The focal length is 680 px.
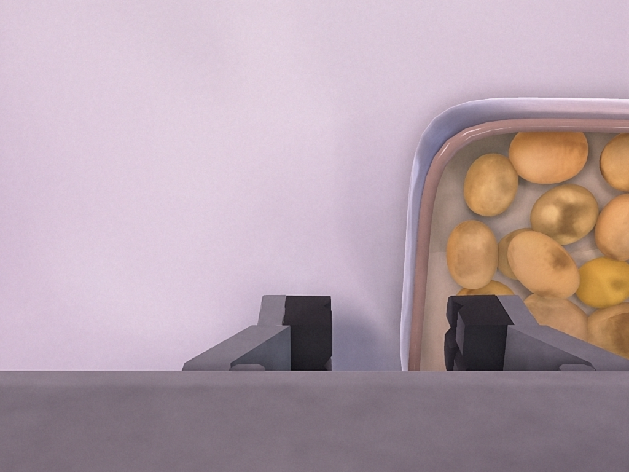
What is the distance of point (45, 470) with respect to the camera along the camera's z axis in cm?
7.7

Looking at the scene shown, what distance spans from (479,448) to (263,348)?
0.05m

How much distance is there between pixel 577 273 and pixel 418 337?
44 millimetres

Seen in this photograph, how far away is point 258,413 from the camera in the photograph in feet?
0.29

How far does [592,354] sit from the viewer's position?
11.8 centimetres

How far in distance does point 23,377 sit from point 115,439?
0.02 m

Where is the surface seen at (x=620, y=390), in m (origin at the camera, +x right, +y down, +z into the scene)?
(0.041, 0.021, 0.092)

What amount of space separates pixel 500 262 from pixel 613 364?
0.247 feet

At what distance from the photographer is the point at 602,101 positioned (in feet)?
0.54

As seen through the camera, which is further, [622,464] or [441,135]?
[441,135]

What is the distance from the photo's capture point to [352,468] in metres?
0.08

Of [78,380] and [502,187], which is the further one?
[502,187]

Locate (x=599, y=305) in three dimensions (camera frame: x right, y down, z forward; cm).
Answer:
(7.8, 1.9, 18.7)

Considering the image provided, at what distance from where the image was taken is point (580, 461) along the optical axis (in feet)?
0.26

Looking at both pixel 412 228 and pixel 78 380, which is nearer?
pixel 78 380

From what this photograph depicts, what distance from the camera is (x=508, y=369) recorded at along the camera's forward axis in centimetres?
13.3

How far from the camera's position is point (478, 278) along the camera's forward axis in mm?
186
